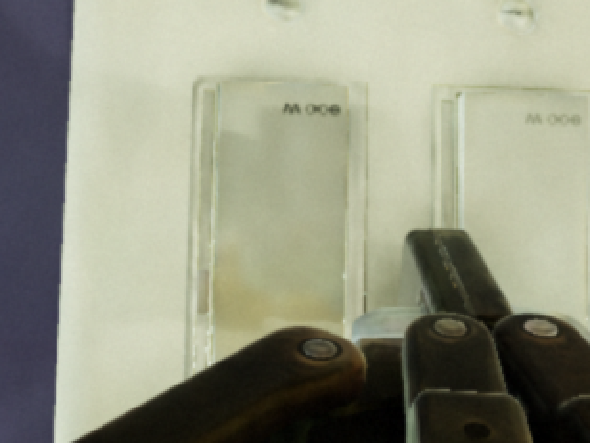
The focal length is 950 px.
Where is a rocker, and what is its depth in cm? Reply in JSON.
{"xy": [305, 137], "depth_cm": 17.8}
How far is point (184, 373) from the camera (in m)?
0.175
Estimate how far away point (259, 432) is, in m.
0.108
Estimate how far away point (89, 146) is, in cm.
18.0
